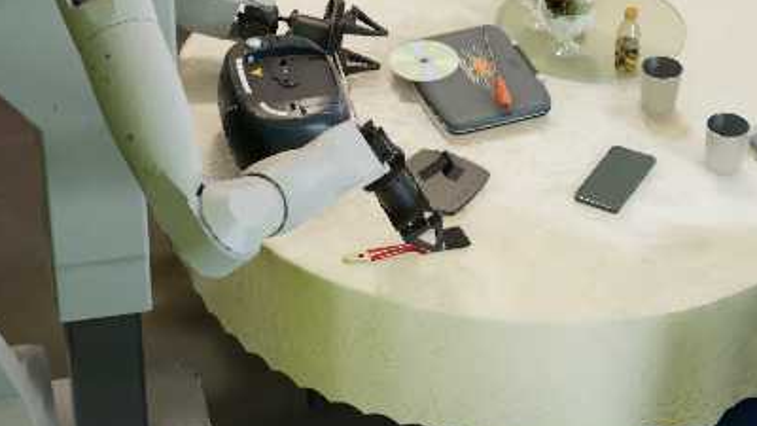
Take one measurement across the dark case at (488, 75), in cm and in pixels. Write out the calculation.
True size ~ 20.5 cm
Endpoints: (418, 92), (533, 65)
Size in the image = sqrt((533 - 418)**2 + (92 - 65)**2) = 118 px
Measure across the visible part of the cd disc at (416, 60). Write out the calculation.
True size ~ 11.8 cm
Endpoints: (390, 60), (459, 60)
Size in the image = 459 - 390 = 69 px
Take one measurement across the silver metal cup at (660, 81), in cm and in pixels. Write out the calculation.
True size ~ 10.3 cm
Endpoints: (656, 117), (663, 57)
Size in the image = sqrt((663 - 656)**2 + (117 - 57)**2) = 60 px
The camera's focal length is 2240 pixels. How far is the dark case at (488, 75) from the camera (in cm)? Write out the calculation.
Distance = focal length * true size / size in the image = 2240 * 20.5 / 118 = 389.2 cm
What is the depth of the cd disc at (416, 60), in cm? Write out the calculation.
Distance = focal length * true size / size in the image = 2240 * 11.8 / 69 = 383.1 cm
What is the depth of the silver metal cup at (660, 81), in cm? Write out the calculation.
Distance = focal length * true size / size in the image = 2240 * 10.3 / 60 = 384.5 cm
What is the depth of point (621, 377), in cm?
343.3
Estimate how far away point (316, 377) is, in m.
3.573
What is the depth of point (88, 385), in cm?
374.8
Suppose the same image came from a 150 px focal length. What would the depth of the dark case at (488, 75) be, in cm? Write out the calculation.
Distance = focal length * true size / size in the image = 150 * 20.5 / 118 = 26.1 cm
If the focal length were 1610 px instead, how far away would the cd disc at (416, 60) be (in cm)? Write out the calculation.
Distance = focal length * true size / size in the image = 1610 * 11.8 / 69 = 275.3 cm
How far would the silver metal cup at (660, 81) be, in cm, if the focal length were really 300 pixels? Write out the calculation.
Distance = focal length * true size / size in the image = 300 * 10.3 / 60 = 51.5 cm
